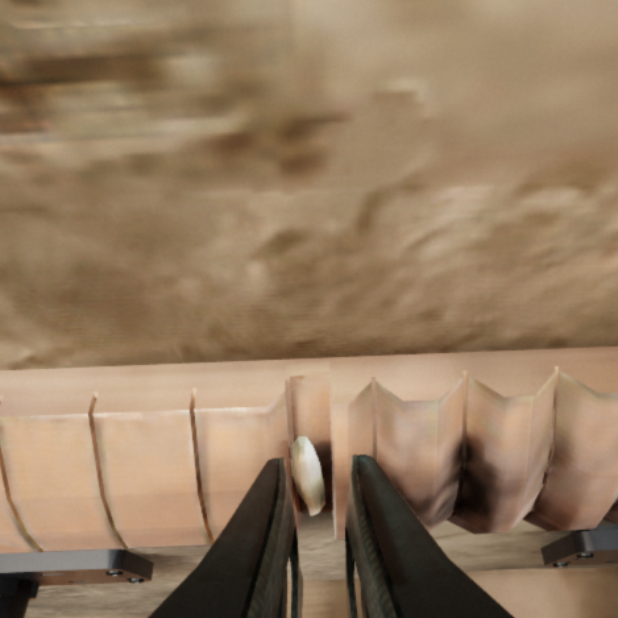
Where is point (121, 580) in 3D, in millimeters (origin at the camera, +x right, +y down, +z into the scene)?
(-123, 178, 335)

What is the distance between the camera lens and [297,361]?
0.370ft

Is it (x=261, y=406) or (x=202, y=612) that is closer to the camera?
(x=202, y=612)

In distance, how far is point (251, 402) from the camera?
10.7 cm

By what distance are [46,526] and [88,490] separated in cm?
1.7

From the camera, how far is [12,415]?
0.11 metres

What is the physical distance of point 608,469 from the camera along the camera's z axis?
111mm

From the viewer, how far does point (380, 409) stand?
4.34 inches

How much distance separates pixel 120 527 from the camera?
119 millimetres

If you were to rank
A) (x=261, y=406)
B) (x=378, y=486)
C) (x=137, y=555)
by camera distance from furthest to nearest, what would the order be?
(x=137, y=555), (x=261, y=406), (x=378, y=486)

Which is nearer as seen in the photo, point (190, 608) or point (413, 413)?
point (190, 608)

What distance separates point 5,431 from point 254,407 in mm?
54

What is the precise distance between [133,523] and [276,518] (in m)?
0.06

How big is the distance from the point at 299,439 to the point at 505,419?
45 millimetres

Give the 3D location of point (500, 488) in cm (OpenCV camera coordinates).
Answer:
(4.4, 4.1, 11.3)

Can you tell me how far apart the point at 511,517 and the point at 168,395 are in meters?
0.09

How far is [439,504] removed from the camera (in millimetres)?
117

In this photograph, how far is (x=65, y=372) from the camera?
11.3 centimetres

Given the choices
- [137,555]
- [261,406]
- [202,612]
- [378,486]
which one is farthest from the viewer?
[137,555]

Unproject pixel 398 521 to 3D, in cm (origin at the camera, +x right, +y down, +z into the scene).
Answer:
(1.3, 2.9, 6.9)

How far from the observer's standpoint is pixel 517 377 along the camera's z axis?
0.355 feet

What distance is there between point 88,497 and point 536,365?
0.10 metres

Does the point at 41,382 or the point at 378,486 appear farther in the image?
the point at 41,382
